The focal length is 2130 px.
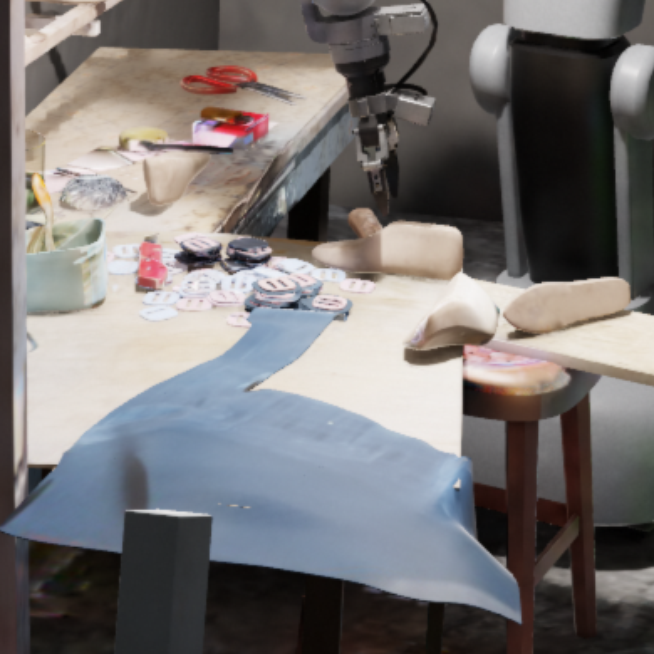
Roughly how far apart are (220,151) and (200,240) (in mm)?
431

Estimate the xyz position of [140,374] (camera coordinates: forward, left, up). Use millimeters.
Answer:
(2407, 211, -54)

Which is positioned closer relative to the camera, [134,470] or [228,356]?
[134,470]

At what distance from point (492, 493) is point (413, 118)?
2.027ft

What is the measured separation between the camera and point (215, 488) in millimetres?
2143

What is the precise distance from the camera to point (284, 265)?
8.903 feet

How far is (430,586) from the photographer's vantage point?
199.0 centimetres

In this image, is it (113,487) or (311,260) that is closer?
(113,487)

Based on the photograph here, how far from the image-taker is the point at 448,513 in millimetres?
2113

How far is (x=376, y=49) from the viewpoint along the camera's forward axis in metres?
2.617

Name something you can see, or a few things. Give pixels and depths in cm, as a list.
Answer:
- red handled scissors (255, 86): 338.7 cm
- wooden stool (498, 396): 265.2 cm
- blue sheet (302, 472): 216.7 cm

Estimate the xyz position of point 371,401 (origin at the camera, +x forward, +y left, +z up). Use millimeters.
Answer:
(2343, -49, -82)

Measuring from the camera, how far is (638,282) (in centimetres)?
325.1

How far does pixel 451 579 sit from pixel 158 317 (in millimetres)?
685

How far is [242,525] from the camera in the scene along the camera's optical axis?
2.098 meters

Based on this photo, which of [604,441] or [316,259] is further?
[604,441]

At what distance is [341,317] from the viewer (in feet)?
8.292

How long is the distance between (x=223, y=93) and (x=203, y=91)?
32 mm
